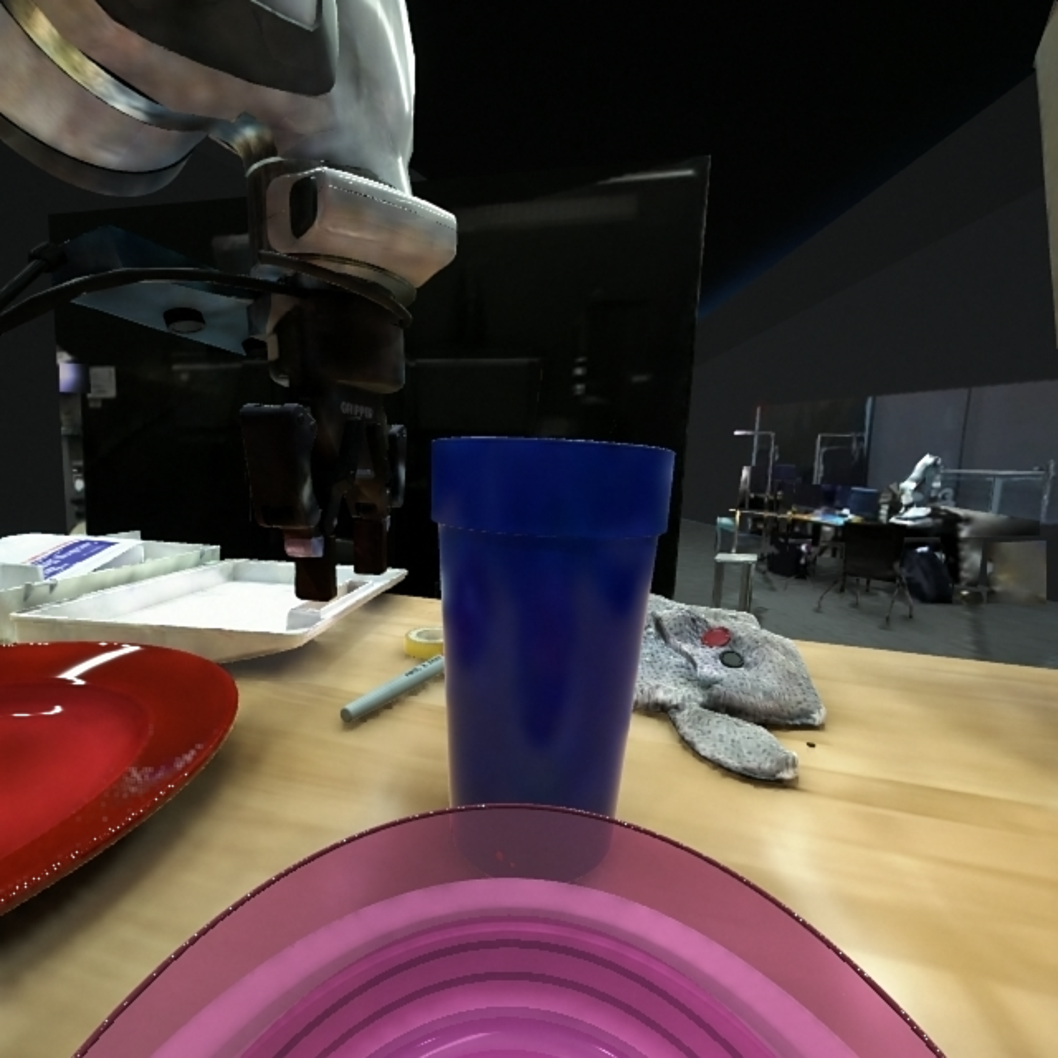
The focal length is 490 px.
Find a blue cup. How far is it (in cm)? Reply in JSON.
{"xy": [506, 536], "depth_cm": 14.7}
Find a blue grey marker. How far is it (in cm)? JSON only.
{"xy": [377, 693], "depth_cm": 28.2}
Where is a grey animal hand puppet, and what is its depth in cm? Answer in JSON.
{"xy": [724, 678], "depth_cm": 30.3}
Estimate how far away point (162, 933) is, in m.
0.144
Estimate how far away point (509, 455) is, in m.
0.141
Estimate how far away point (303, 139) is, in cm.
23.2
